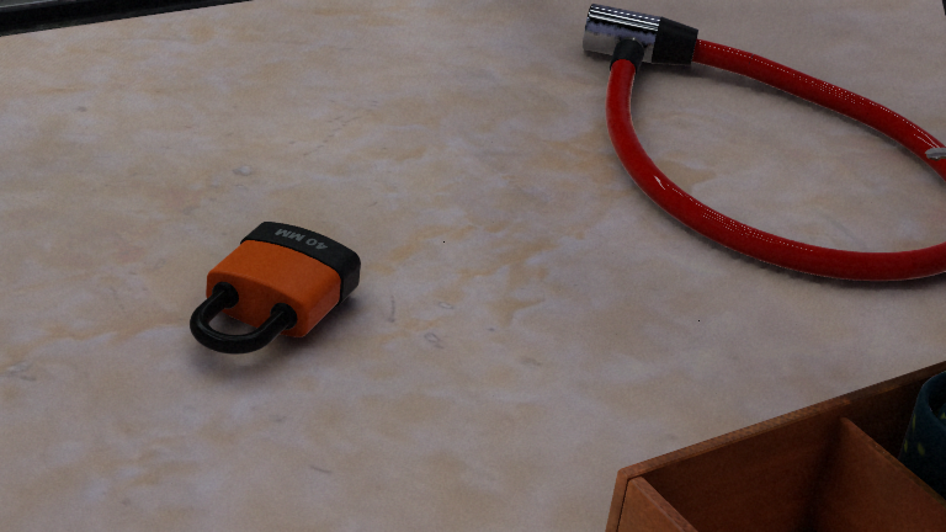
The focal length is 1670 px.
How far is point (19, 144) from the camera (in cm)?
74.2
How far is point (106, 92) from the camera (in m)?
0.79
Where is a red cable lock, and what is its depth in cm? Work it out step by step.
Position in the image: (616, 22)
Edge pixels: (585, 25), (694, 47)
Size in the image = √((694 − 585)² + (47 − 25)²) = 111 px
Physical size ≈ 5.9 cm
Depth = focal length × physical size ÷ size in the image = 1670 × 5.9 ÷ 111 = 88.8 cm
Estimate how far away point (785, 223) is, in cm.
76.4
